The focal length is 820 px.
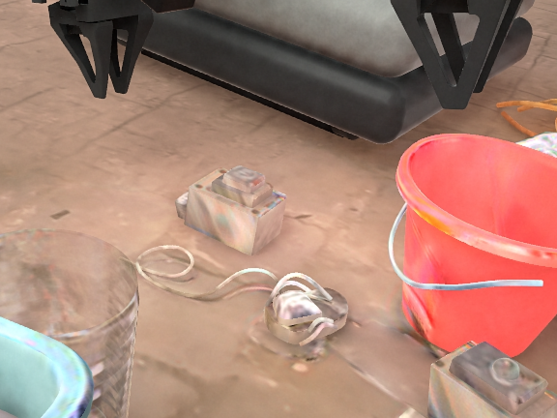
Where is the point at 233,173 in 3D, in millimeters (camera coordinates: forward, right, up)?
(713, -39, 31)

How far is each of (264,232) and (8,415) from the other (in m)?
0.382

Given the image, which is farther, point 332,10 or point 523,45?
point 523,45

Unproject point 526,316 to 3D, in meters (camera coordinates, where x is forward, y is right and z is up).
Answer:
(0.599, 0.183, -0.080)

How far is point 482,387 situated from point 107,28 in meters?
0.426

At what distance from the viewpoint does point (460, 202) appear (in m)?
0.709

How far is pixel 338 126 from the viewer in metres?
0.883

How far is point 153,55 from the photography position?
1084 mm

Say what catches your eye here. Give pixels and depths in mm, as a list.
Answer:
- red plastic bucket (513, 245): 541 mm
- small transformer (209, 200): 714 mm

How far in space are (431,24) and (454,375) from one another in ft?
1.394

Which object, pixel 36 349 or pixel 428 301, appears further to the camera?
pixel 428 301

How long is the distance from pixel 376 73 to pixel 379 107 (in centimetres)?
4.0

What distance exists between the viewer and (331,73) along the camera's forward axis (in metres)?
0.868

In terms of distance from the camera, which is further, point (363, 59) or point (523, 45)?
point (523, 45)

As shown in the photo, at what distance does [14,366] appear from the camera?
1.164 ft

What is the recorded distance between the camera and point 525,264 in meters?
0.558

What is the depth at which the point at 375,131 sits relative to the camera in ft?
2.804

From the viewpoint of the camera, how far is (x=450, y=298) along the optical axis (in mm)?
604
